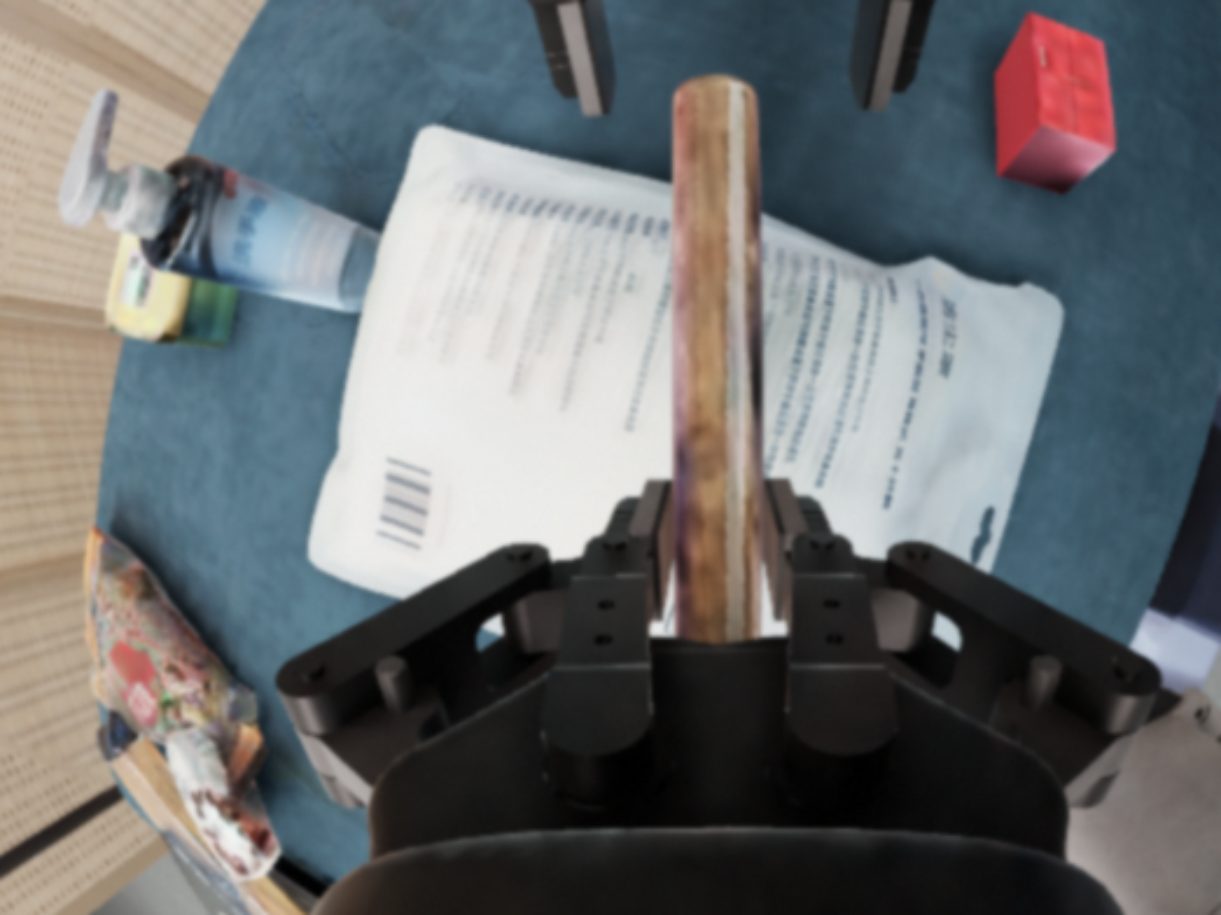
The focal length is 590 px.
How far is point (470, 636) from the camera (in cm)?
9.0
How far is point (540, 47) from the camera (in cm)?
27.7
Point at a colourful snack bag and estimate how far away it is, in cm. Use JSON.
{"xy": [155, 638], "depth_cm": 25.0}
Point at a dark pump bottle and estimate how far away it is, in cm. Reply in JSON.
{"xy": [328, 257], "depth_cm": 22.4}
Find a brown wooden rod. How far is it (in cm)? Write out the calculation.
Position in the image: (724, 150)
Edge pixels: (672, 359), (763, 359)
Apparent size = 763 - 672 = 91 px
Real size ≈ 2.3 cm
Depth = focal length × real size / apparent size = 590 × 2.3 / 91 = 14.9 cm
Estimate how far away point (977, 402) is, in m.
0.257
